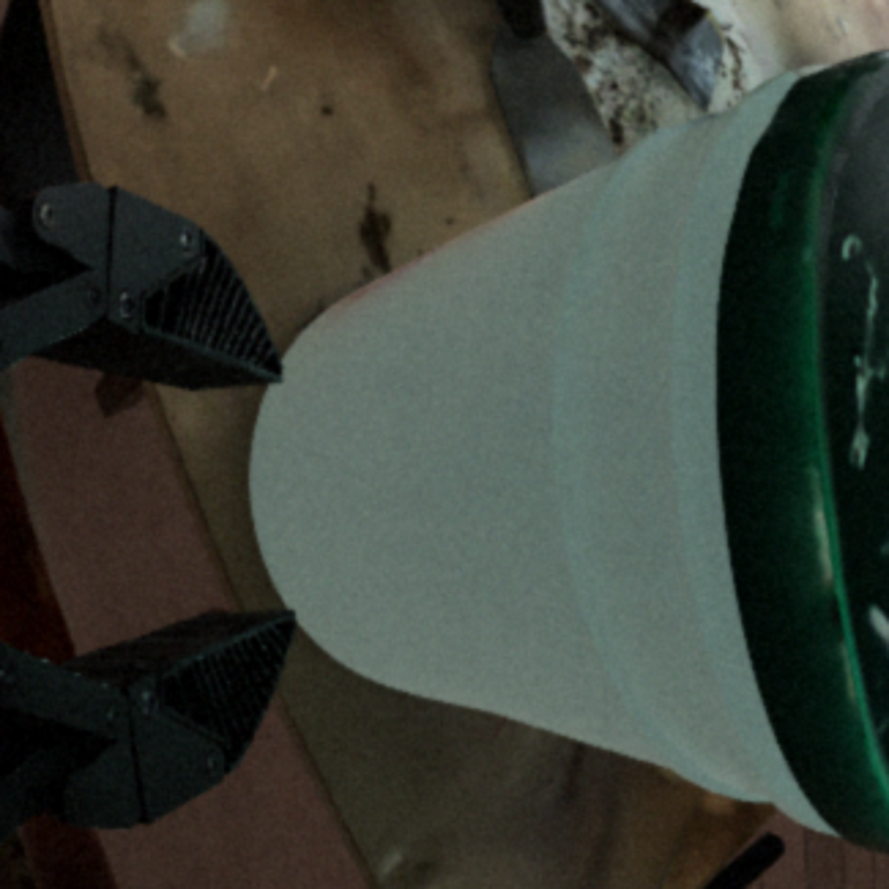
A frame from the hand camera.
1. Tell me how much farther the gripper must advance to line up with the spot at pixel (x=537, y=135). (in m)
0.187 meters
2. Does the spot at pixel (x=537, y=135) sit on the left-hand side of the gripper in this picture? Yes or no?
No
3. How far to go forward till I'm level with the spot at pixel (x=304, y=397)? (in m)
0.059 meters
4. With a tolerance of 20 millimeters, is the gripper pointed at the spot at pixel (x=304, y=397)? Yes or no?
No
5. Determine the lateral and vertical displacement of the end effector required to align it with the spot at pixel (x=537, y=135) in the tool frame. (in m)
Right by 0.050 meters and up by 0.174 meters
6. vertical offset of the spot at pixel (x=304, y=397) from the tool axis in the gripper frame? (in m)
Up by 0.031 meters
